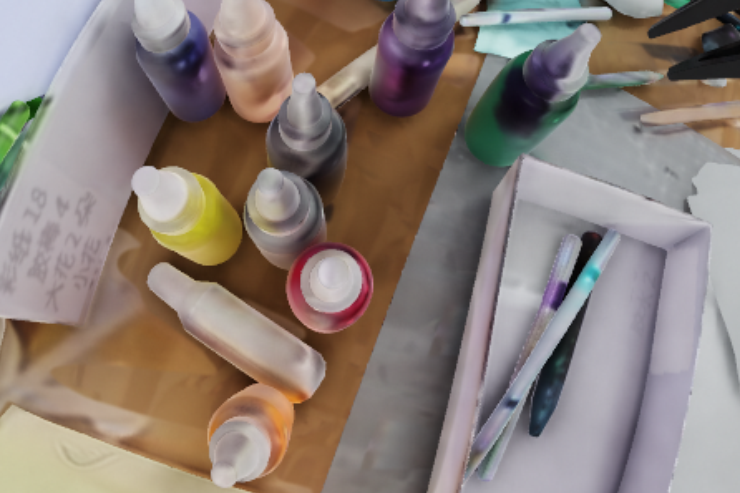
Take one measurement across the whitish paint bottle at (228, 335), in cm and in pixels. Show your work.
Physical size ≈ 2.7 cm
Edge pixels: (217, 353), (250, 305)
Apparent size = √((250 − 217)² + (353 − 305)²) = 58 px
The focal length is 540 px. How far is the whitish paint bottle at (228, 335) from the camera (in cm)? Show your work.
Distance = focal length × physical size / apparent size = 540 × 2.7 / 58 = 25.1 cm
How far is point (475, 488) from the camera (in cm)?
26.3
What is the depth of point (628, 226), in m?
0.267
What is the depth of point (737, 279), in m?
0.296
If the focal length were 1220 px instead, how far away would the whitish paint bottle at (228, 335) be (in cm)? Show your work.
Distance = focal length × physical size / apparent size = 1220 × 2.7 / 58 = 56.8 cm
